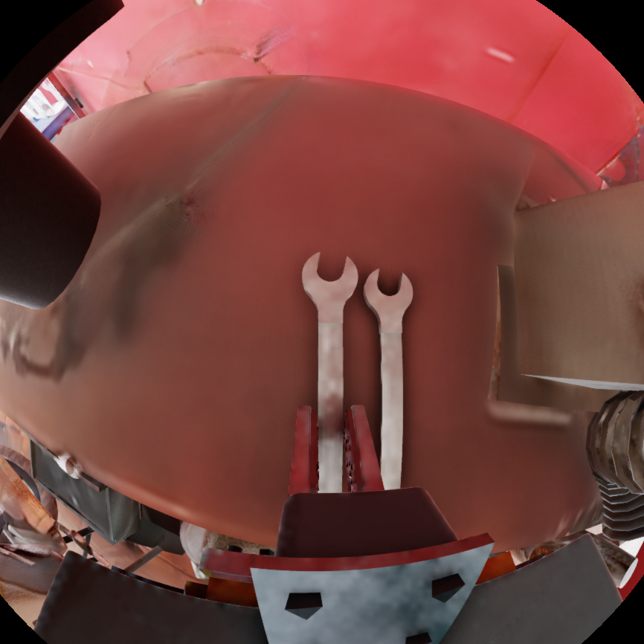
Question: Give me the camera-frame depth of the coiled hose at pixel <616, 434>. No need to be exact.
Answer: Approx. 0.09 m

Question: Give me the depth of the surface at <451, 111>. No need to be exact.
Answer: Approx. 0.20 m

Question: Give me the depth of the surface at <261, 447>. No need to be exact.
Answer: Approx. 0.15 m

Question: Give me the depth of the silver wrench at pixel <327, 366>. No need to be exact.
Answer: Approx. 0.12 m

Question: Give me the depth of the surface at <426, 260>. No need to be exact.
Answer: Approx. 0.17 m

